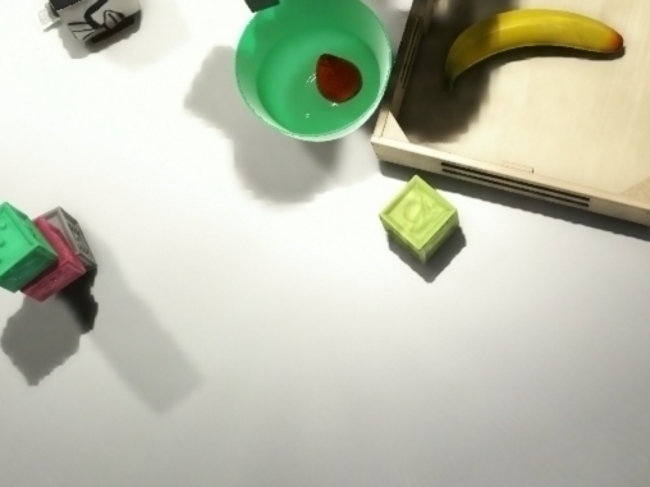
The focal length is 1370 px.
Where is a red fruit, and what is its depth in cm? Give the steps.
Position in the image: (337, 72)
Edges: (316, 78), (362, 78)
Apparent size = 362 - 316 = 46 px
Actual size ≈ 4.5 cm
Depth = focal length * actual size / apparent size = 1370 * 4.5 / 46 = 134.0 cm
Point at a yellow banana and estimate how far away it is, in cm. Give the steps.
Position in the image: (499, 37)
Edges: (446, 59), (601, 22)
Apparent size = sqrt((601 - 446)^2 + (59 - 22)^2) = 159 px
Actual size ≈ 15.6 cm
Depth = focal length * actual size / apparent size = 1370 * 15.6 / 159 = 134.4 cm
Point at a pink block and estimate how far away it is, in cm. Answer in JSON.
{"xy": [55, 271], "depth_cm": 128.1}
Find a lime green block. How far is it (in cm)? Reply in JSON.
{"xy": [431, 221], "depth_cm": 130.4}
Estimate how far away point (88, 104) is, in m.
1.420
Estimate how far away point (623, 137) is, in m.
1.351
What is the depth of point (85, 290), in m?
1.375
